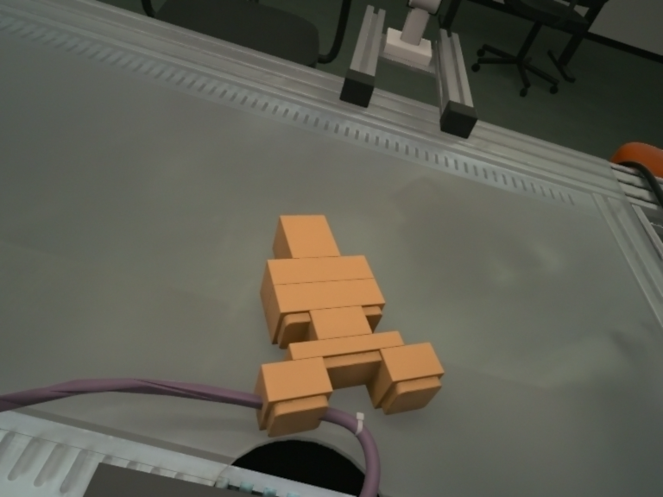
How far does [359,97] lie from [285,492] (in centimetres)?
40.5

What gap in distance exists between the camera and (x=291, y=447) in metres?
0.270

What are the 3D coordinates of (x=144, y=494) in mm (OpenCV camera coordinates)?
(-77, 102, 187)

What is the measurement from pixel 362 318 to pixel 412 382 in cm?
4.3

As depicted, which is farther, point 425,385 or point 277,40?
point 277,40

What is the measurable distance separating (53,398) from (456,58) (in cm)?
62.5

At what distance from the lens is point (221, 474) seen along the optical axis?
212 millimetres

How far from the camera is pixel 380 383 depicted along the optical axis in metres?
0.241

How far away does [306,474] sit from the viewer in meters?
0.261

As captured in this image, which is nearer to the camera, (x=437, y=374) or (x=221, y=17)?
(x=437, y=374)

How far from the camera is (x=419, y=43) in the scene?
0.671 metres

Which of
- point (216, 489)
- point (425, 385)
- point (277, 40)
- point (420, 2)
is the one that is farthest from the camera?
point (277, 40)

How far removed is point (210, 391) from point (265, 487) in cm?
5.3

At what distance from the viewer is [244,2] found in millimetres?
1529

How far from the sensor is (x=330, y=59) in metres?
1.472

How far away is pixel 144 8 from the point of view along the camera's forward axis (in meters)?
1.361

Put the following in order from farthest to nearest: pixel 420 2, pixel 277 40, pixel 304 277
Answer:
1. pixel 277 40
2. pixel 420 2
3. pixel 304 277

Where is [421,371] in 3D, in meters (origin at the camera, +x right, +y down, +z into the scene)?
(0.047, 0.064, 0.236)

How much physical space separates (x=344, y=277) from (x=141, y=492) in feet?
0.479

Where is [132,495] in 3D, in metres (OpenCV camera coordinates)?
(-0.082, 0.101, 0.185)

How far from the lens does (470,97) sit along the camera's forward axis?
54.0 centimetres

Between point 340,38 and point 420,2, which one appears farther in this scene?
point 340,38

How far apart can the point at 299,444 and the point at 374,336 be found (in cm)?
8.7
